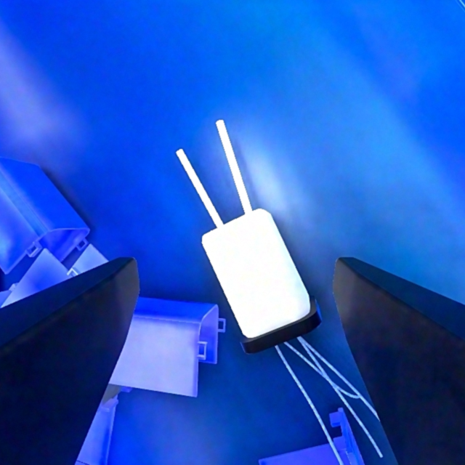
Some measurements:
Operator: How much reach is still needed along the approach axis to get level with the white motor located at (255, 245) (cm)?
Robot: Roughly 1.7 centimeters.
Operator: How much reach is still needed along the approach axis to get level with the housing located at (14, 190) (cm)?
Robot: Roughly 4.2 centimeters.
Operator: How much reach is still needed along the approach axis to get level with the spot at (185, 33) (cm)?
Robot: Roughly 7.8 centimeters.
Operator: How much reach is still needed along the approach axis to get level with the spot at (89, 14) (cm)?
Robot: Roughly 9.1 centimeters.
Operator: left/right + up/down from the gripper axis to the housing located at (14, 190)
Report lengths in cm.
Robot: Move the gripper 8.3 centimeters to the left and 1.2 centimeters up.
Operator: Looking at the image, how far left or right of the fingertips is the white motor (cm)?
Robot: For the white motor: 0.6 centimeters to the right.
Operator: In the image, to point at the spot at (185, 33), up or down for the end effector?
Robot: Up, toward the spot at (185, 33).
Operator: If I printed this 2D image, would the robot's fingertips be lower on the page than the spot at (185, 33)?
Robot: Yes.
